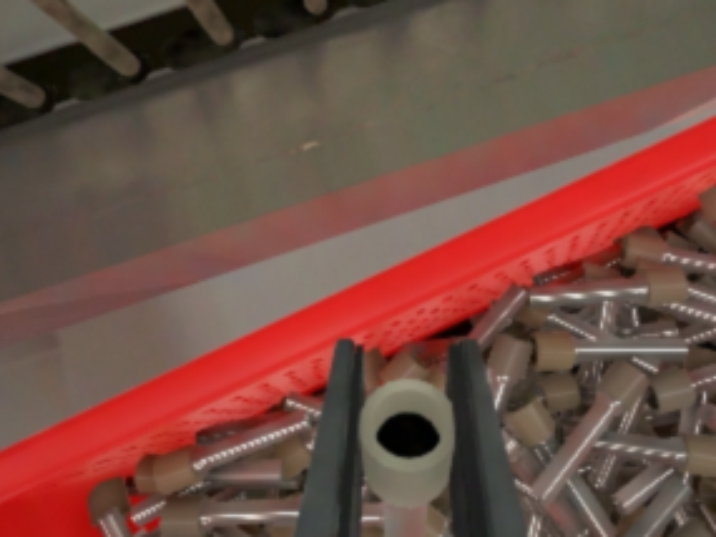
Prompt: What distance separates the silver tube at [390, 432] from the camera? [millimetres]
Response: 133

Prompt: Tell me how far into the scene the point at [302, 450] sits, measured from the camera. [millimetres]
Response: 337

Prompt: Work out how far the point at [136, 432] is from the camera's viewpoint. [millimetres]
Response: 263

